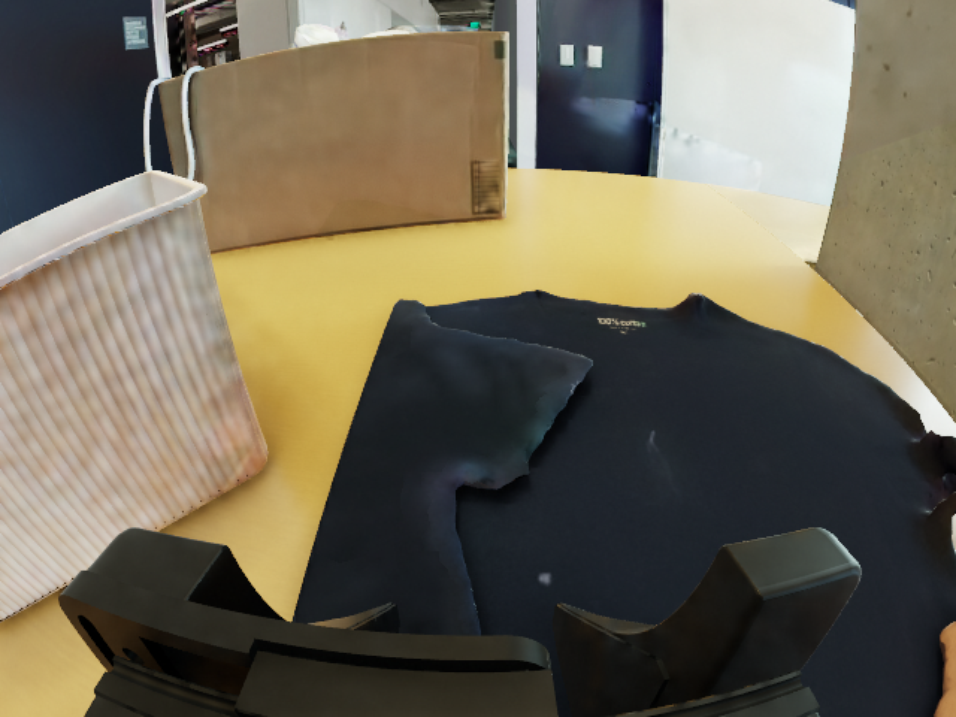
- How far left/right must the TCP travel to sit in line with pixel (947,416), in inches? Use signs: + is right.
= 16.5
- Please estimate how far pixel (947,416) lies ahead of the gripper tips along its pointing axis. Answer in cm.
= 11.2
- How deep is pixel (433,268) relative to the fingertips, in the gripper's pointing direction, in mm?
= 385
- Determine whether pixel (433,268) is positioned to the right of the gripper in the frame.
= no
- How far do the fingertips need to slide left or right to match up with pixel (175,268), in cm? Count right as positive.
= -12.8
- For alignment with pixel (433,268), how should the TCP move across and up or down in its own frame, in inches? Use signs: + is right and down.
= -1.8, -2.6
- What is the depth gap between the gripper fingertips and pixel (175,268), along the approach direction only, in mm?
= 60
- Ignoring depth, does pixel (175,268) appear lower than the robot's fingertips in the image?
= no
